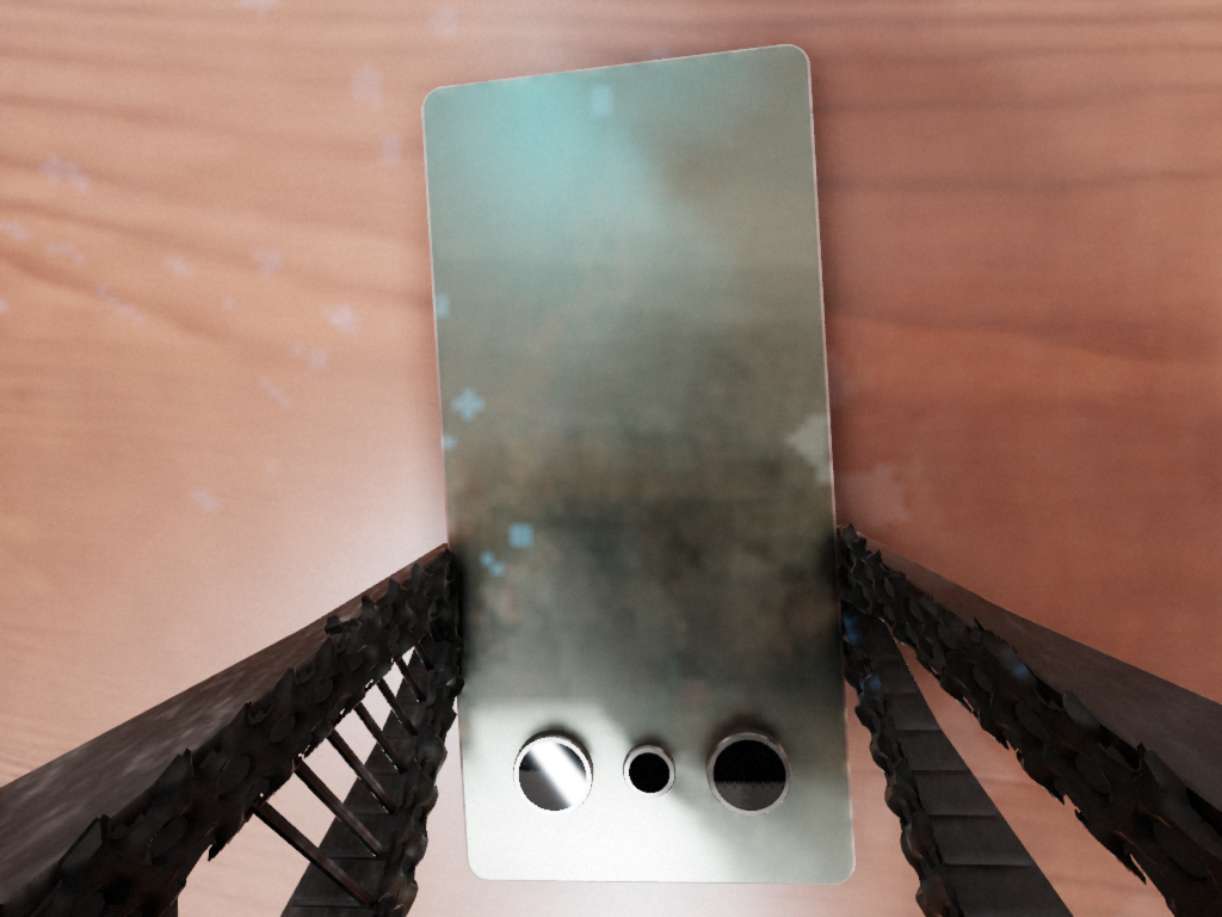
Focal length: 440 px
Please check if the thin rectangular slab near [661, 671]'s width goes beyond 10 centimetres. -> no
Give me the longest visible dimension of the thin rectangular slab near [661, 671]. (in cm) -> 16.2 centimetres
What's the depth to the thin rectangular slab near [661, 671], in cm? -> 8.7 centimetres
